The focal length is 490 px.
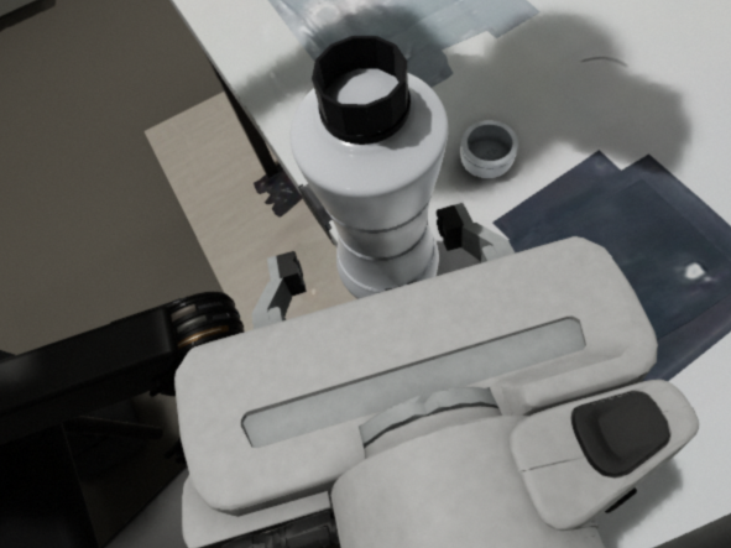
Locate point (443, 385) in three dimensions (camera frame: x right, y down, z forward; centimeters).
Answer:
(3.1, 4.5, 19.7)

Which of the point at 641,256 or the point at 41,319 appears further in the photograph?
the point at 41,319

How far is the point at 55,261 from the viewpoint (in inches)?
50.48

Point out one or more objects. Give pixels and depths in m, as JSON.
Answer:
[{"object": "white bottle", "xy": [377, 141], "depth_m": 0.185}]

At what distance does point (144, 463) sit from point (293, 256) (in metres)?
1.005

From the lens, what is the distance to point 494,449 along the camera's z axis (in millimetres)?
155

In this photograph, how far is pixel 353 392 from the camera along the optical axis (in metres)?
0.201

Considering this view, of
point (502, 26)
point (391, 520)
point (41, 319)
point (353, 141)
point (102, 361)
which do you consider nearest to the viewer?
point (391, 520)

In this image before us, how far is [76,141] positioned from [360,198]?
1537 millimetres

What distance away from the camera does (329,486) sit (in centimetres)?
18.8

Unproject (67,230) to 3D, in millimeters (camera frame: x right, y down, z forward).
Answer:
(-788, -115, 1316)

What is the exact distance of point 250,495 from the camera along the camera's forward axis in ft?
0.598

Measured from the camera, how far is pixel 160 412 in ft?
3.610

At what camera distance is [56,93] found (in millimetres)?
1519

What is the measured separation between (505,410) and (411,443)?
0.150 feet

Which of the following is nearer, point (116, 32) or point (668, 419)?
point (668, 419)

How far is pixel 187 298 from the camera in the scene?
0.614m

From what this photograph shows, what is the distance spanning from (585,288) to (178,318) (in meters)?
0.510
